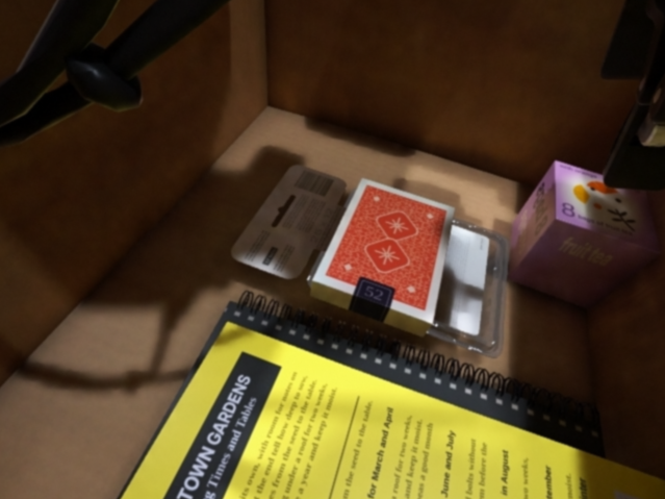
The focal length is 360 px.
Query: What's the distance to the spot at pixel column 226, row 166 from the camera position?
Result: approximately 30.6 cm
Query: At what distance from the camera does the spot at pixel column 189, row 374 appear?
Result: approximately 18.6 cm
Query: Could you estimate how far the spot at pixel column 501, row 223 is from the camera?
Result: approximately 30.0 cm
